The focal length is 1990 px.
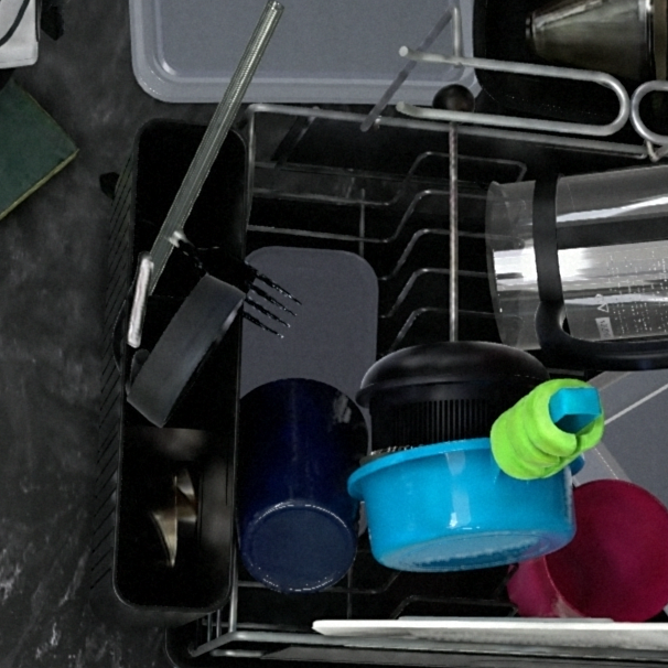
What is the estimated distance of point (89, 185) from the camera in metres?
1.20

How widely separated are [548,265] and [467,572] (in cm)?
21.5

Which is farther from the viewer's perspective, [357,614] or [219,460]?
[357,614]

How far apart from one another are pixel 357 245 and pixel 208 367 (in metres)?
0.15

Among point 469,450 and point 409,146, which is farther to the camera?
point 409,146

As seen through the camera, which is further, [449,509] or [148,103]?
[148,103]

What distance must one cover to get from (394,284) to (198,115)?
0.16 metres

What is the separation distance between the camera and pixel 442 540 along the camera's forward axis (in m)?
0.96

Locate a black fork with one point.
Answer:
[237, 273]

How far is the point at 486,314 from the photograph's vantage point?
1.11 metres

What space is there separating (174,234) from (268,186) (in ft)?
0.52

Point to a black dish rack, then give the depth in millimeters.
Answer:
(389,146), 1119 millimeters

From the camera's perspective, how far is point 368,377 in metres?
1.03

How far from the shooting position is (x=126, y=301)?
1024mm

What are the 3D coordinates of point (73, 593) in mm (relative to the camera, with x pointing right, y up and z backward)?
(-150, -150, -1142)

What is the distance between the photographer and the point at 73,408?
1166 mm

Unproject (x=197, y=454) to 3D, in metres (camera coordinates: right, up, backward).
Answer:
(-0.075, -0.066, -1.089)

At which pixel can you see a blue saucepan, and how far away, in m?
[541, 438], 0.890 m

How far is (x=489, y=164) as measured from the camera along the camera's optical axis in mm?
1146

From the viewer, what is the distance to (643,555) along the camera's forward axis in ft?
3.54
